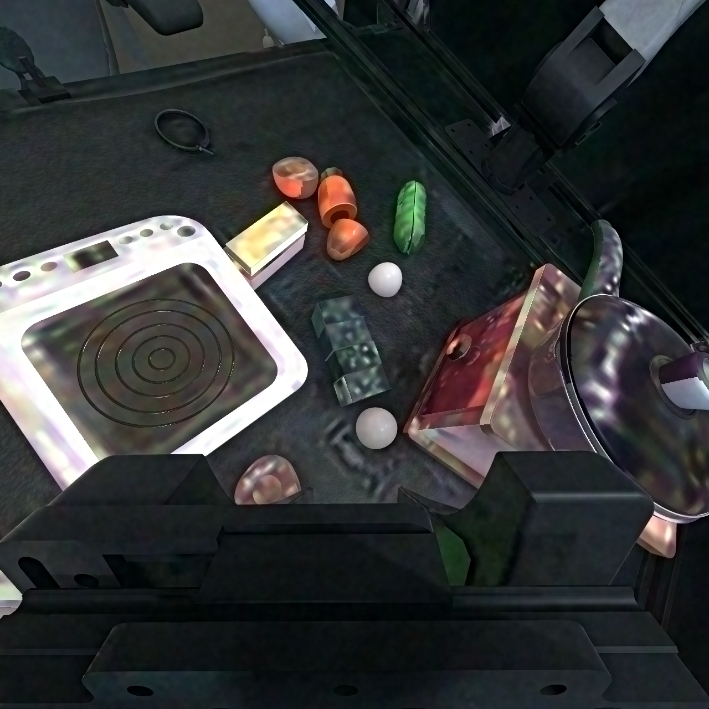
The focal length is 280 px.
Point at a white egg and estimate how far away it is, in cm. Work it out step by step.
Location: (379, 424)
Opposite edges: (355, 428), (397, 428)
Apparent size = 397 - 355 = 42 px
True size: about 3.6 cm
Depth = focal length * true size / apparent size = 280 * 3.6 / 42 = 24.0 cm
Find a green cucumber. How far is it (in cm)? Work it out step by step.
Location: (411, 207)
Opposite edges: (407, 254), (412, 180)
Apparent size = sqrt((412 - 407)^2 + (254 - 180)^2) = 74 px
True size: about 8.2 cm
Depth = focal length * true size / apparent size = 280 * 8.2 / 74 = 31.0 cm
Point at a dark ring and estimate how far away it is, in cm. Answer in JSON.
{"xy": [165, 113], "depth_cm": 27.4}
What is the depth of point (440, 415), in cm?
22.9
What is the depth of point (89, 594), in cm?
3.6
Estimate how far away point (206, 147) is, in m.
0.278
